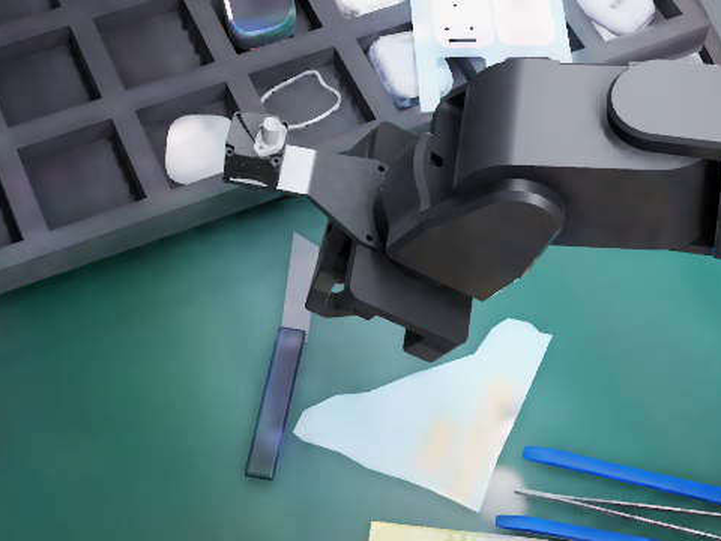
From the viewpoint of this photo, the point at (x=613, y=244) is 0.627 metres away.
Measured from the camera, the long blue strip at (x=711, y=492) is 0.766 metres away.
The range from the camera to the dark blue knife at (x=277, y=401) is 0.785 metres.
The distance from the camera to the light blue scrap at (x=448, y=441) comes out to 0.779 metres.
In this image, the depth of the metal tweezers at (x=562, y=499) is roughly 0.760 metres.
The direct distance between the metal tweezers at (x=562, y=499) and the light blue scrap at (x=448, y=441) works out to 0.068 metres.
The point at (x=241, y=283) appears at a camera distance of 0.830 metres.
